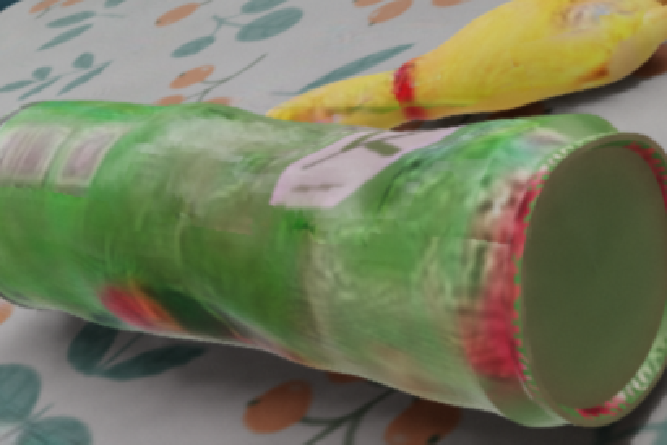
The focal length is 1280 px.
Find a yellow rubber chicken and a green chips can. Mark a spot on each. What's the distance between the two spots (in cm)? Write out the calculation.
Yellow rubber chicken: at (589, 52), depth ≈ 40.2 cm
Green chips can: at (271, 208), depth ≈ 29.2 cm
Difference across the image ≈ 11.1 cm
Depth difference = 40.2 − 29.2 = 11.0 cm
Straight-line distance = √(difference across the image² + depth difference²) = √(11.1² + 11.0²) = 15.6 cm
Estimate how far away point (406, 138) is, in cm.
28.5
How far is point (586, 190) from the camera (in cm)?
25.7
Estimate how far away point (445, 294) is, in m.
0.247
